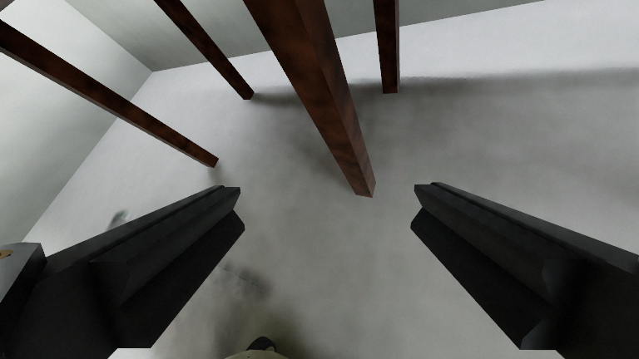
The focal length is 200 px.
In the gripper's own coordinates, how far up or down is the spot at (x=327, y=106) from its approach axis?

0.081 m up

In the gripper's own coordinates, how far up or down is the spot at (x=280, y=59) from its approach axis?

0.145 m up

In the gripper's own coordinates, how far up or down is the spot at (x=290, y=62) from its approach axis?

0.140 m up

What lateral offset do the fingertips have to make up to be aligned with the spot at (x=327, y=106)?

0.006 m to the right

